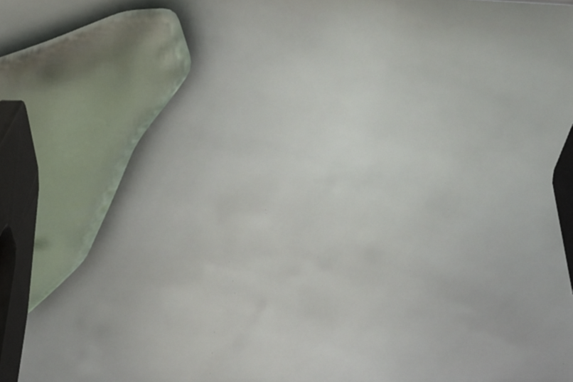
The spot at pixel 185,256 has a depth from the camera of 37.8cm.
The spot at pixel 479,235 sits 29.3cm from the gripper's fingertips.
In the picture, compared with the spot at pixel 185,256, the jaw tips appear higher.
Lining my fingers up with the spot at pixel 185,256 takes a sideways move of 2.1cm to the left.
